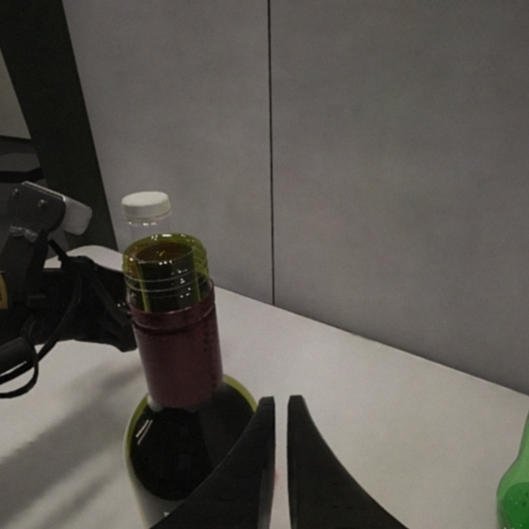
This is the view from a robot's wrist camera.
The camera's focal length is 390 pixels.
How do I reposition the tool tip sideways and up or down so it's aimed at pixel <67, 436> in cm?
19.4 cm left, 15.2 cm down.
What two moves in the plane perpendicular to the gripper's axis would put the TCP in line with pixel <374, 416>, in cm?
8.2 cm right, 14.7 cm down.
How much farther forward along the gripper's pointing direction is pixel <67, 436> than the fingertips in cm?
20.2 cm.
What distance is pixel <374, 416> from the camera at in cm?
36.7 cm.
